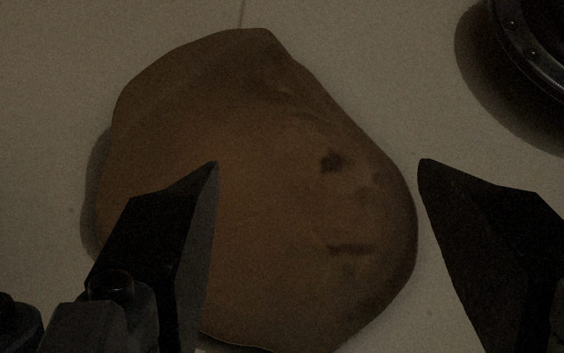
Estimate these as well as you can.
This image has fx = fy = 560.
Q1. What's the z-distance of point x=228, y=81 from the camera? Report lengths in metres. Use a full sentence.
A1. Seen from the camera, point x=228, y=81 lies at a depth of 0.390 m.

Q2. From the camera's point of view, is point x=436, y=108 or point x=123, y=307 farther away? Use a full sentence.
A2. Comparing how far point x=123, y=307 and point x=436, y=108 are from the camera, the farther is point x=436, y=108.

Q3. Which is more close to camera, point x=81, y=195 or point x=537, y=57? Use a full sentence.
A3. Comparing point x=81, y=195 and point x=537, y=57, the smaller distance from the camera belongs to point x=81, y=195.

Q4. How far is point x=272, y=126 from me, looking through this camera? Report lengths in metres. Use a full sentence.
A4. Along the camera's viewing axis, point x=272, y=126 is 0.393 m out.

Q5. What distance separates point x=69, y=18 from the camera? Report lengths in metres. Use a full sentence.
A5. The depth of point x=69, y=18 is 0.435 m.

